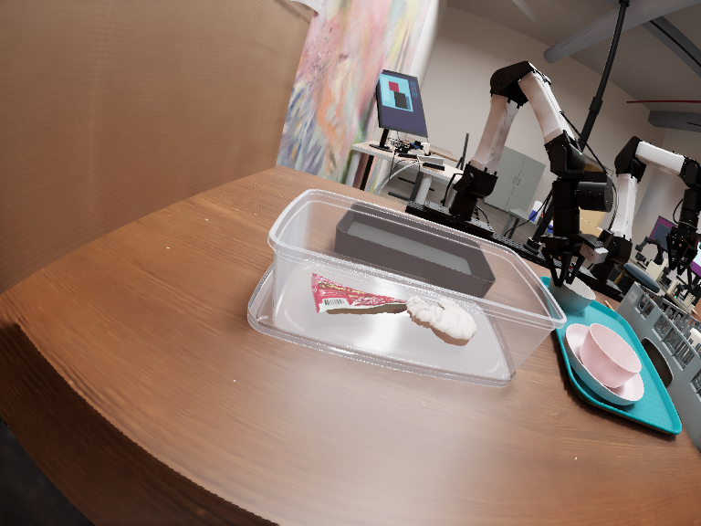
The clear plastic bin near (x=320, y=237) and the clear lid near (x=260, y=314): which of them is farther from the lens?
the clear plastic bin
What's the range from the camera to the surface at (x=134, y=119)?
roughly 0.332 m
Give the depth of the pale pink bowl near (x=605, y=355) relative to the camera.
roughly 0.322 m
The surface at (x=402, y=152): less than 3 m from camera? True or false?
true
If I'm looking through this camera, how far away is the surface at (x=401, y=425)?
roughly 0.246 m
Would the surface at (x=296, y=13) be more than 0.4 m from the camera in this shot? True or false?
true
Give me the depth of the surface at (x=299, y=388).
roughly 0.256 m
